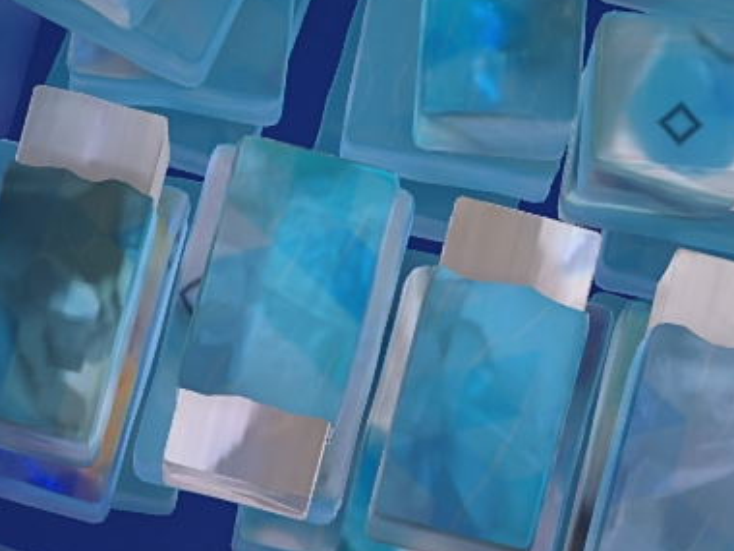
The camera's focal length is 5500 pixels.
The surface at 601,155 and the surface at 82,279: distance, in metres? Round it. Leave out the unit. Answer: 0.2
how about the blue tissue packet at pixel 259,298, is it farther than 3 metres from the camera
Answer yes or no. Answer: No.
What's the z-distance of the surface at 601,155 from the camera, in metres? Round it. Leave out the unit. Answer: 2.2
What's the depth to the surface at 29,377, in metres? Round it. Leave out the unit. Answer: 2.2
Give me the depth of the surface at 209,503. I need it in metres. Round it. Leave out the unit. Answer: 2.4
Range to the surface at 601,426, in metres? Round it. Leave out the unit. Answer: 2.3
